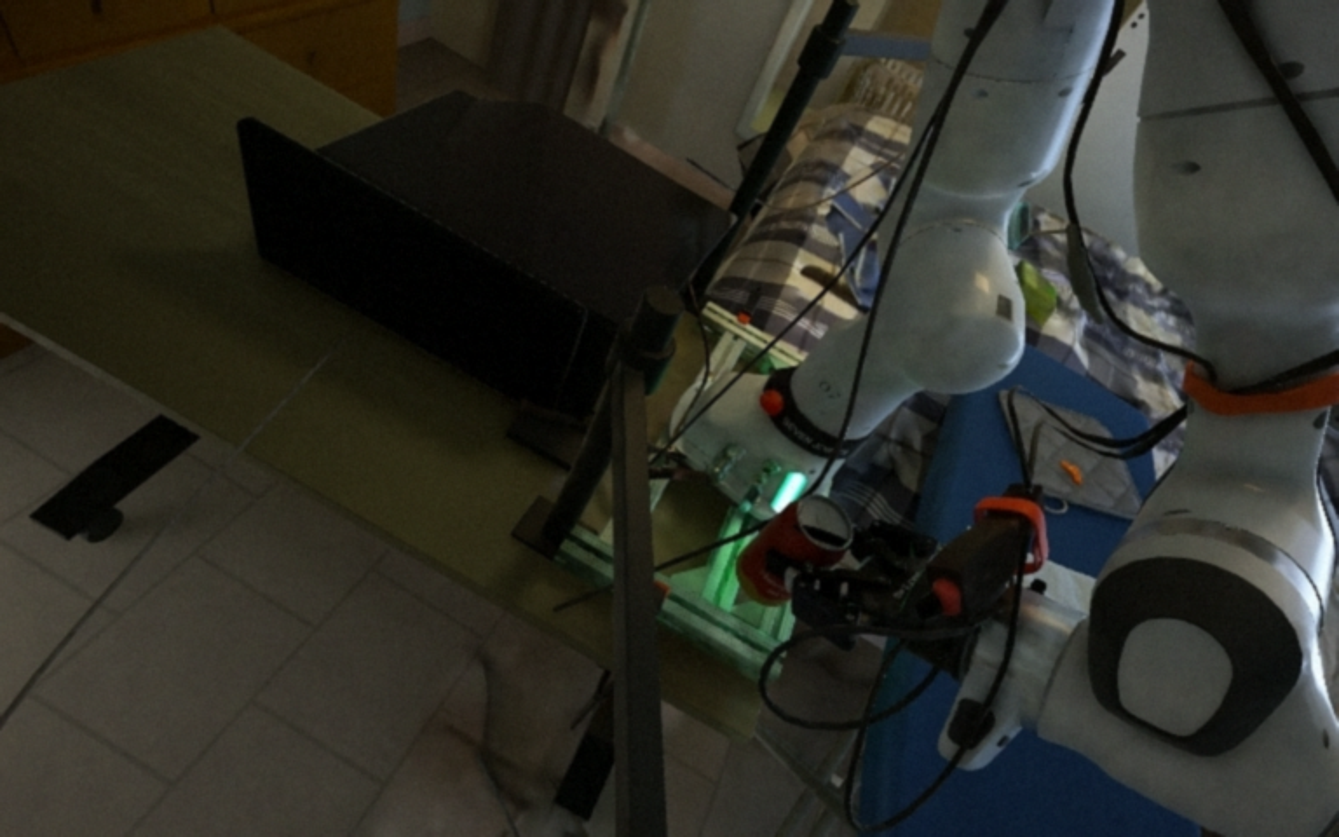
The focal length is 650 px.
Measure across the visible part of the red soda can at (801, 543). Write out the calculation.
Physical size ≈ 12.1 cm
Edges: (749, 596), (840, 505)
Size in the image = sqrt((840 - 749)^2 + (596 - 505)^2) = 129 px
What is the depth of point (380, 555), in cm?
145.0
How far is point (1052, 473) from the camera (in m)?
0.95
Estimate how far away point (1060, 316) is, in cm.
156.3
